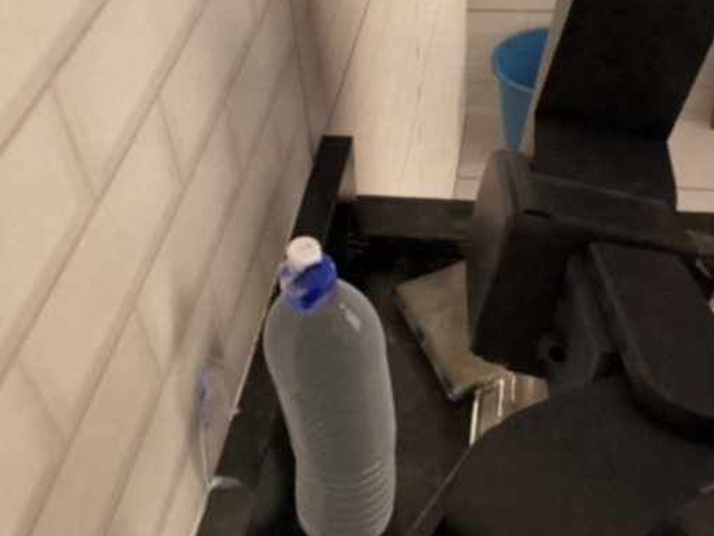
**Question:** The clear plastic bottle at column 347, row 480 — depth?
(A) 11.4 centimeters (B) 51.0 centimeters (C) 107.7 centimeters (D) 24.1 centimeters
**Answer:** (B) 51.0 centimeters

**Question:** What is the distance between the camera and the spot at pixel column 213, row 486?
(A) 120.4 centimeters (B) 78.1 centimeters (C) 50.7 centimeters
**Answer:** (C) 50.7 centimeters

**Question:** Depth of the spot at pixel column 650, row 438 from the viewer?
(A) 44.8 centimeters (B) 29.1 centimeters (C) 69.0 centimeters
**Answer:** (B) 29.1 centimeters

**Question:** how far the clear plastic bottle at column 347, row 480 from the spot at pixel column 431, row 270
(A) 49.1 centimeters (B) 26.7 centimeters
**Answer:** (B) 26.7 centimeters

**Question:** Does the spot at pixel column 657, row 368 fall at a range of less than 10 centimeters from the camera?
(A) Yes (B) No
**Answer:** (B) No

